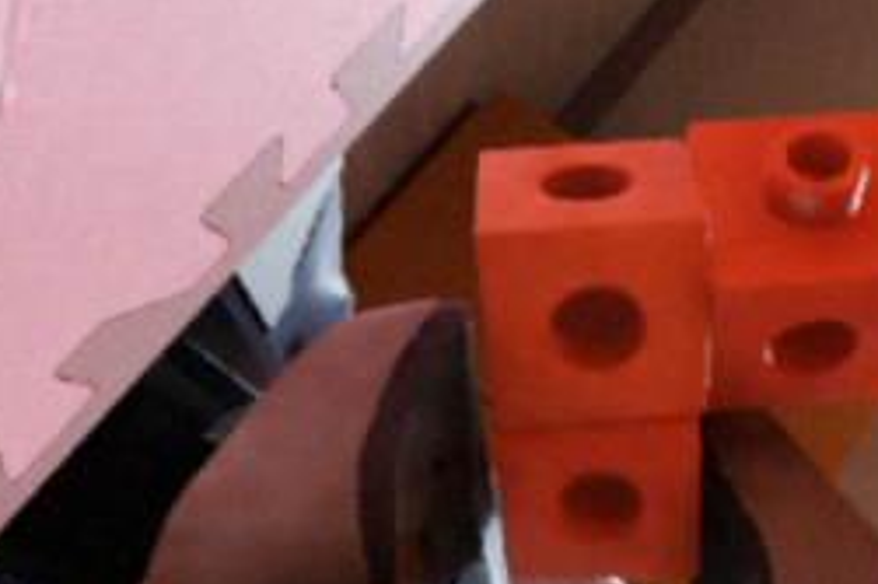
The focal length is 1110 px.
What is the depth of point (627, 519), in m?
0.113
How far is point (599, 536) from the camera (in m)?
0.113
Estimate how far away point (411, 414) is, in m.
0.088
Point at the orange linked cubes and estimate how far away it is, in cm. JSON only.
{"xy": [596, 257], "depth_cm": 9.4}
